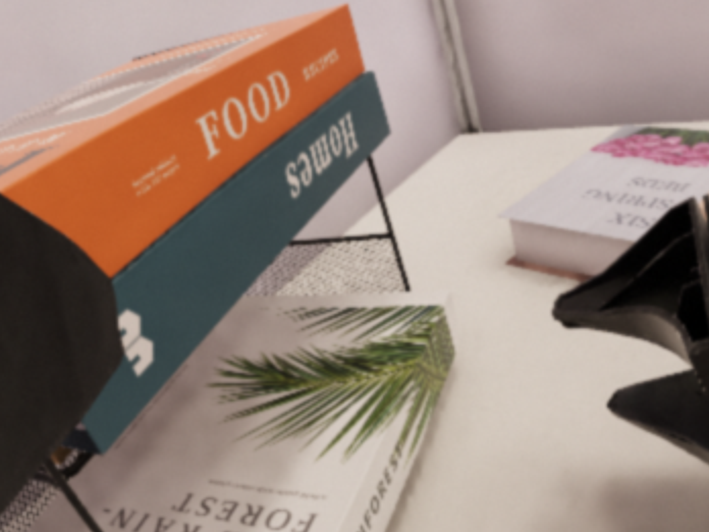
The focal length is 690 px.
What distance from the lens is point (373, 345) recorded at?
41.9 centimetres

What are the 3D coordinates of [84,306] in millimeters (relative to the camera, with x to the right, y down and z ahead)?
(-35, 6, 86)

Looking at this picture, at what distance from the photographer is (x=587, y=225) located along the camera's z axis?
1.650ft

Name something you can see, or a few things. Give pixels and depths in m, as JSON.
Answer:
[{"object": "orange book", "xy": [129, 172], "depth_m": 0.214}, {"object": "dark teal book", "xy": [174, 270], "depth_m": 0.230}]

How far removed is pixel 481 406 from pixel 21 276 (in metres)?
0.387

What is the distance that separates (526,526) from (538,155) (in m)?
0.533

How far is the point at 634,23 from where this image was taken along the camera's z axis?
792 mm

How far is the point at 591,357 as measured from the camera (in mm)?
436

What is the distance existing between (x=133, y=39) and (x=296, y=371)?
1.080 feet

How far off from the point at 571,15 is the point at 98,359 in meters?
0.880

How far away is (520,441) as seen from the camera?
390 millimetres

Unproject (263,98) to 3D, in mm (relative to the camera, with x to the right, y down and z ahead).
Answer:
(-40, -71, 290)

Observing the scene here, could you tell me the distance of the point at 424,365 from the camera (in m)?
0.401

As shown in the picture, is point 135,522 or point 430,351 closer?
point 135,522

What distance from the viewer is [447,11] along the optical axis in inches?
35.96

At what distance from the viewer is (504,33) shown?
90.2 cm
